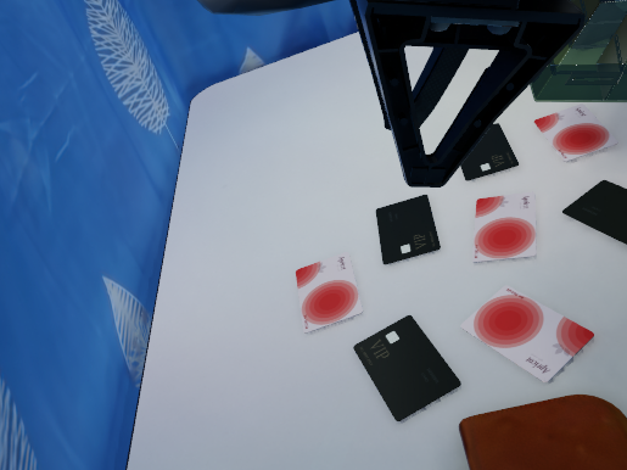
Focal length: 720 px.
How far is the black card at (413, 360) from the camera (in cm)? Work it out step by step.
Real size ≈ 5.4 cm
Opposite edges: (374, 384), (435, 348)
Size in pixels = √((435 - 374)² + (384 - 348)²) = 71 px
Distance from the camera = focal length × real size / size in pixels = 720 × 5.4 / 71 = 54.8 cm
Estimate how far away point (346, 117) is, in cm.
91.6
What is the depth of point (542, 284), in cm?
57.5
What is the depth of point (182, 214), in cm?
85.5
